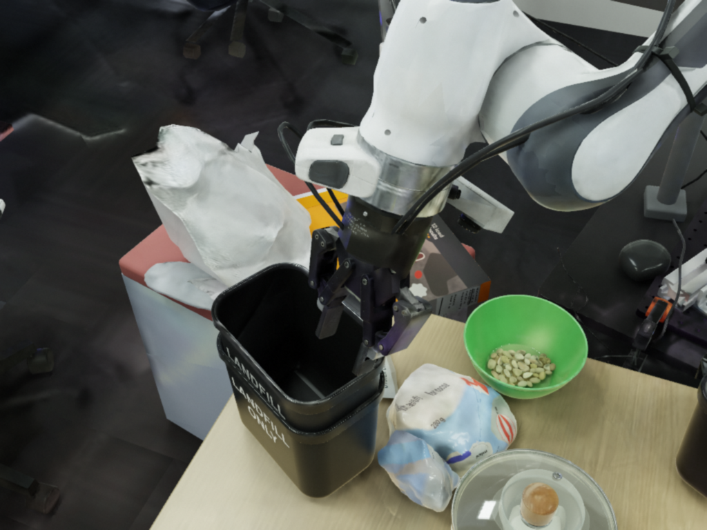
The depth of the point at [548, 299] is 1.20 m.
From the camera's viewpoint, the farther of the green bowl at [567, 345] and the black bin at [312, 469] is the green bowl.
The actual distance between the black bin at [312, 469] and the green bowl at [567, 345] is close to 0.39 m.
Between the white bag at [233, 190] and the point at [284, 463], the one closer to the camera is the point at [284, 463].
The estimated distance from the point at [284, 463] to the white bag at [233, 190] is 0.52 m.
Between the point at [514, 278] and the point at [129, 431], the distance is 1.09 m.
